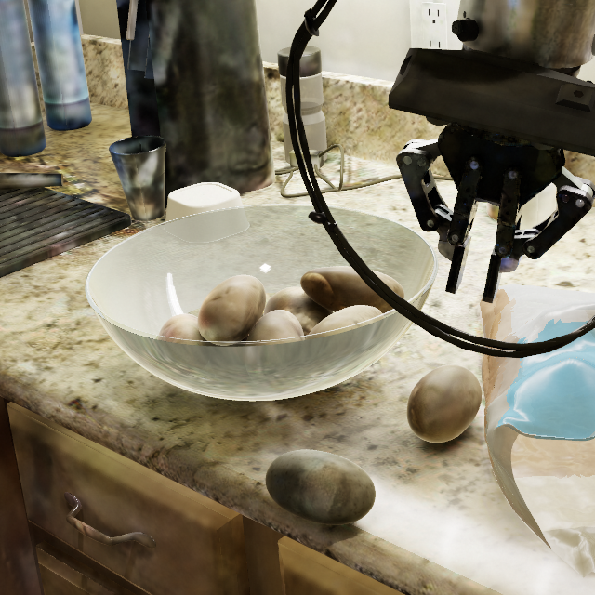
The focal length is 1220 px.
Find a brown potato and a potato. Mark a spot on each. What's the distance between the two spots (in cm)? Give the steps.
Brown potato: pixel (428, 417), depth ~ 89.9 cm
Potato: pixel (324, 478), depth ~ 82.4 cm
Gap across the image ~ 8.5 cm
Depth gap = 89.9 - 82.4 = 7.5 cm
Total distance = sqrt(gap across the image**2 + depth gap**2) = sqrt(8.5**2 + 7.5**2) = 11.3 cm
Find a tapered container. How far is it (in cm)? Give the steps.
Position in the image: (138, 191)
Edges: (137, 135), (137, 221)
Size in pixels = 221 - 135 = 86 px
True size ~ 10.1 cm
Distance = focal length * true size / size in pixels = 1220 * 10.1 / 86 = 143.3 cm
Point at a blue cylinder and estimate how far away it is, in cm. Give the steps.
Position in the image: (61, 111)
Edges: (38, 67), (83, 59)
Size in pixels = sqrt((83 - 38)**2 + (67 - 59)**2) = 46 px
True size ~ 6.6 cm
Distance = focal length * true size / size in pixels = 1220 * 6.6 / 46 = 175.0 cm
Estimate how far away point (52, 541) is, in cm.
124.7
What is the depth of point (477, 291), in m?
1.18
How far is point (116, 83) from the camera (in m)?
1.87
